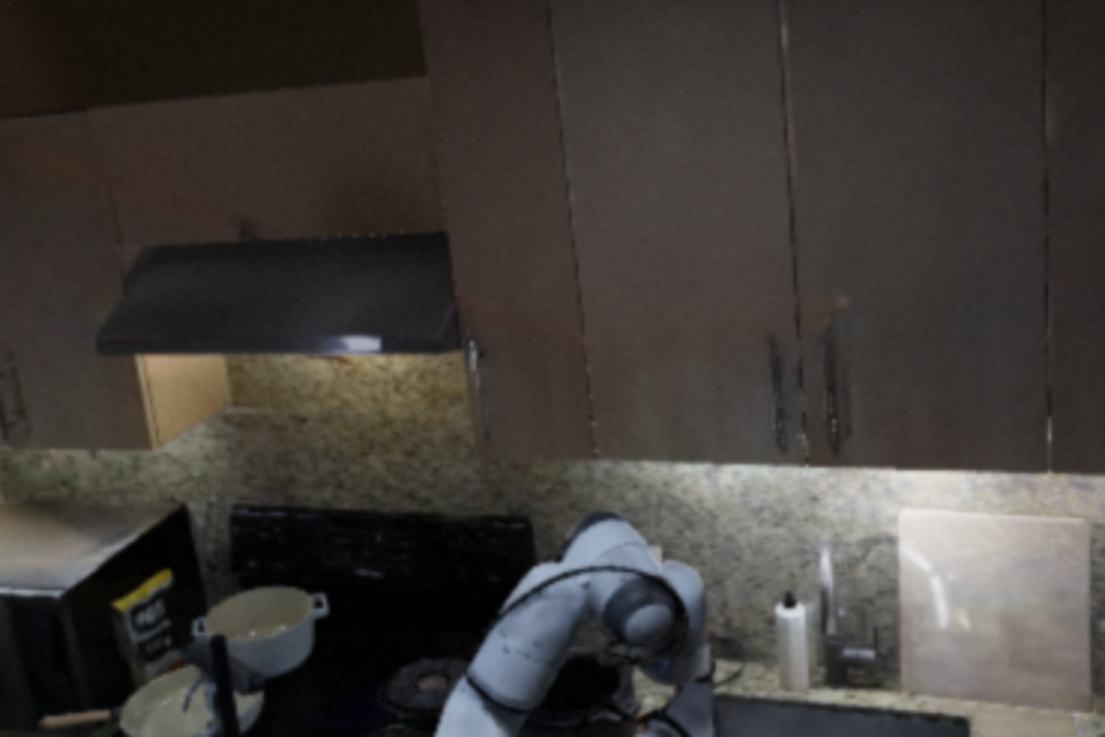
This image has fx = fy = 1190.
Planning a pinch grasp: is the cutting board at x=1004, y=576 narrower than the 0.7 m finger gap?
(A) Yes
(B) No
(A) Yes
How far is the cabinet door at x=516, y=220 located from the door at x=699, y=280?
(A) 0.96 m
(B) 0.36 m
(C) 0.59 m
(B) 0.36 m
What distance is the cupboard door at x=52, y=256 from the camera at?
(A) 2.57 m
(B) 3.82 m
(A) 2.57 m
